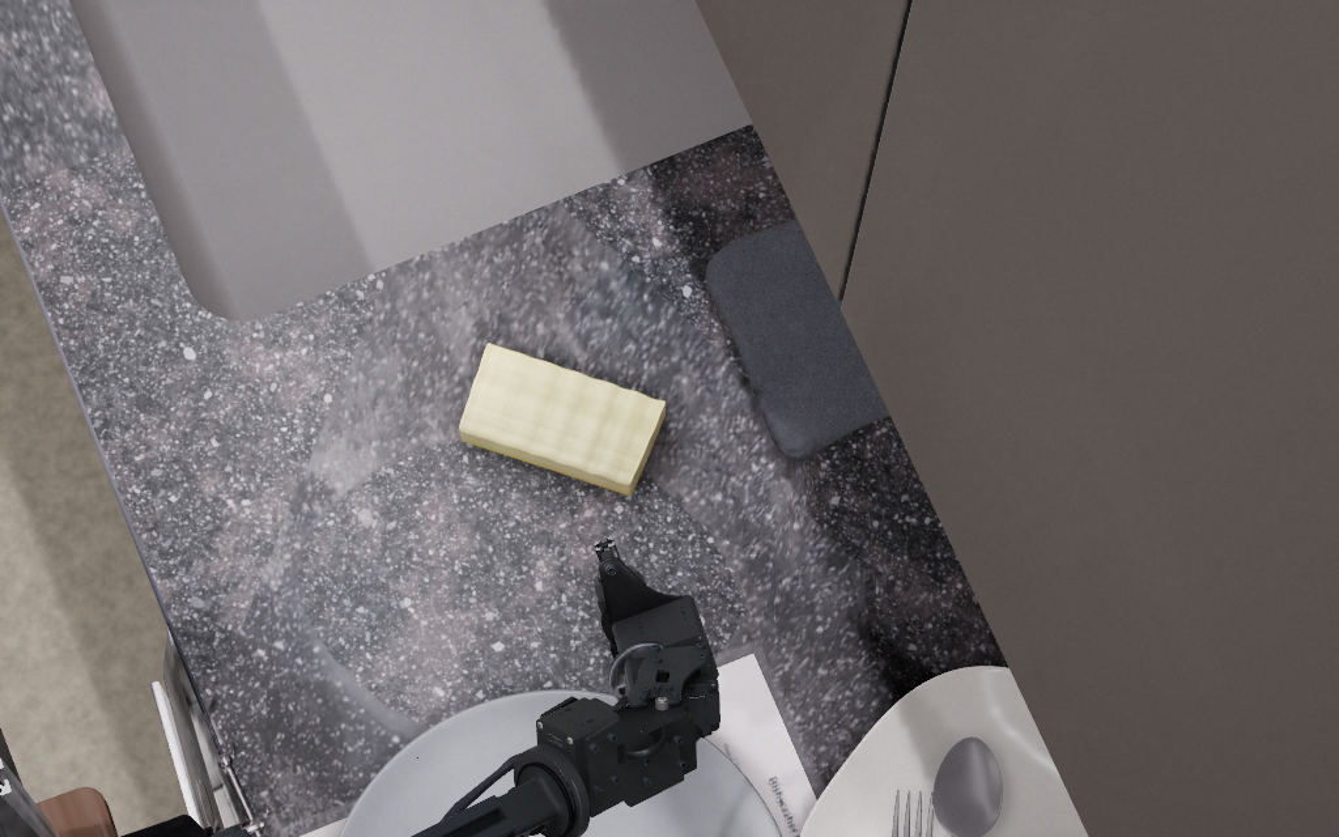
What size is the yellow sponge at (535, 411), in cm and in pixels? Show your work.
True span: about 10.9 cm
Opposite edges: (470, 390), (651, 449)
Apparent span = sqrt((651 - 470)^2 + (449 - 390)^2) = 190 px
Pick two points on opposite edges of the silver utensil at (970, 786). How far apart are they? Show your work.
True span: about 3.9 cm
Opposite edges: (933, 786), (1002, 786)
Apparent span = 1002 - 933 = 69 px
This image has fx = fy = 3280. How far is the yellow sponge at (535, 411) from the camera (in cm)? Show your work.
Depth = focal length * true span / apparent span = 3280 * 10.9 / 190 = 188.2 cm
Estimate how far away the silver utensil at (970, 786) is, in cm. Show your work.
Depth = focal length * true span / apparent span = 3280 * 3.9 / 69 = 185.4 cm
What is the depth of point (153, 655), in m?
2.782
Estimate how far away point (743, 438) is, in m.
1.906
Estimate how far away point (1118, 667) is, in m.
1.126
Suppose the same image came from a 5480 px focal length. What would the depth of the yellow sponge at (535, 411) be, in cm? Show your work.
Depth = focal length * true span / apparent span = 5480 * 10.9 / 190 = 314.4 cm
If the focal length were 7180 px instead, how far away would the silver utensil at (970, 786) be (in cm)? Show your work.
Depth = focal length * true span / apparent span = 7180 * 3.9 / 69 = 405.8 cm
